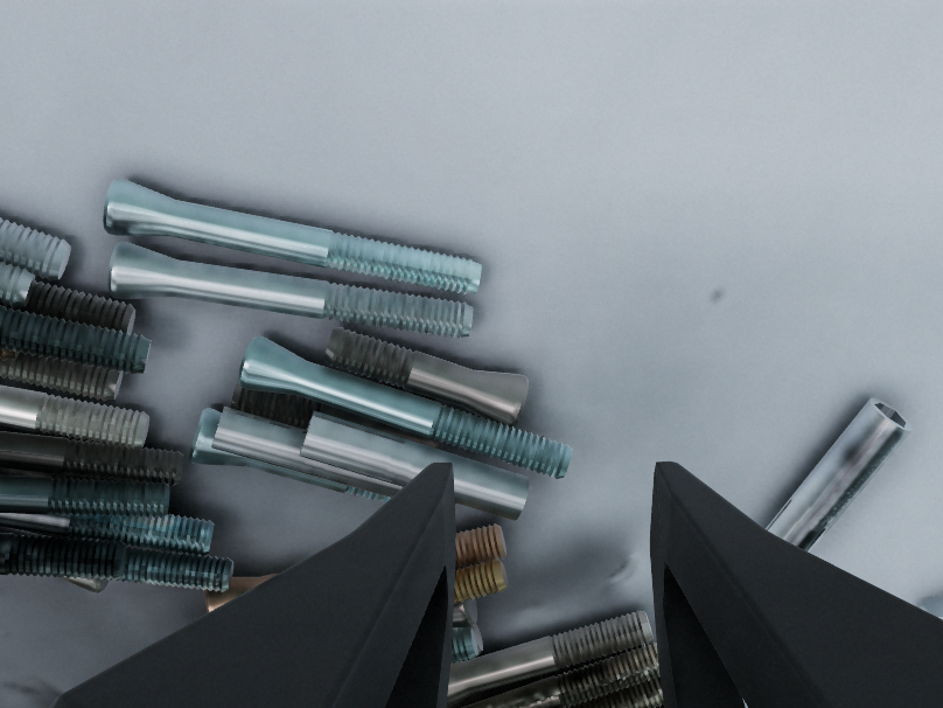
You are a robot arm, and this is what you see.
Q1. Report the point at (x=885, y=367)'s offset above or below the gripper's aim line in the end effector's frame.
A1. The TCP, moving up or down in the tool frame to center on the point at (x=885, y=367), needs to go 0.024 m down.

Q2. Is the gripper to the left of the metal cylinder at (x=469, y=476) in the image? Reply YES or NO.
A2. NO

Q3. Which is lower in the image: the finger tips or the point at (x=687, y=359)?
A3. In the image, the finger tips appear lower than the point at (x=687, y=359).

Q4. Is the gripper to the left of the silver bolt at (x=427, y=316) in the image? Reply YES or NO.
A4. NO

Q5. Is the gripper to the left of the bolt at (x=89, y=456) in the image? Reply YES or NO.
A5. NO

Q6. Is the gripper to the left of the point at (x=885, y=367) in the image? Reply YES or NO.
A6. YES

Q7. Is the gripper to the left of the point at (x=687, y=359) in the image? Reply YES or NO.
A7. YES

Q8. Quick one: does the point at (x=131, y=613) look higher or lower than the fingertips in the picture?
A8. The point at (x=131, y=613) is lower in the picture.

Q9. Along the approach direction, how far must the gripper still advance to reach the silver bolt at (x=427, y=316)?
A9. 0.069 m in the pointing direction.

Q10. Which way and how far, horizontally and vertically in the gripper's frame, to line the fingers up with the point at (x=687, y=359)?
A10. To center the point at (x=687, y=359) on the tool axis, the gripper moves 0.029 m to the right and 0.021 m down.

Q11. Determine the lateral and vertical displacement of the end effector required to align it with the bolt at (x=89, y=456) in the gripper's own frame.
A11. Move 0.090 m to the left and 0.035 m down.

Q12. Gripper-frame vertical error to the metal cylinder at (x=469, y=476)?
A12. The up/down offset of the metal cylinder at (x=469, y=476) from the tool axis, in the gripper's frame, is 0.035 m down.

